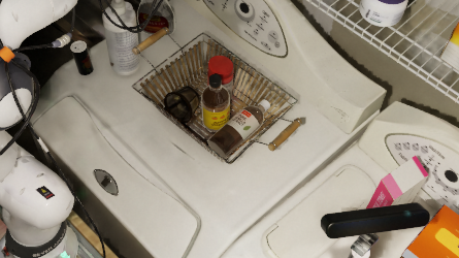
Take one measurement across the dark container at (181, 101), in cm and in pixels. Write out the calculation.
Actual size: about 7.5 cm
Edge pixels: (172, 91), (193, 113)
Apparent size = sqrt((193 - 172)^2 + (113 - 91)^2) = 30 px
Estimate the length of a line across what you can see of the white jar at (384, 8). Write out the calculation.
Actual size: about 9.9 cm
Edge pixels: (360, 1), (403, 14)
Apparent size = sqrt((403 - 360)^2 + (14 - 1)^2) = 45 px
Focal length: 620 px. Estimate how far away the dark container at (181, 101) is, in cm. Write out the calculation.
Depth = focal length * actual size / apparent size = 620 * 7.5 / 30 = 155.0 cm
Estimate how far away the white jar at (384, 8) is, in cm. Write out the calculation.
Depth = focal length * actual size / apparent size = 620 * 9.9 / 45 = 136.4 cm
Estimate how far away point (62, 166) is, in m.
1.670
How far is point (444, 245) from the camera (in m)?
1.111
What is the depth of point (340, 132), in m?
1.596
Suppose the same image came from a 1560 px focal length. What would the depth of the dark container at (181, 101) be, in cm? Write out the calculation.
Depth = focal length * actual size / apparent size = 1560 * 7.5 / 30 = 390.0 cm
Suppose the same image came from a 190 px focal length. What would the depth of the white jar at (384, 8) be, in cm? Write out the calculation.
Depth = focal length * actual size / apparent size = 190 * 9.9 / 45 = 41.8 cm
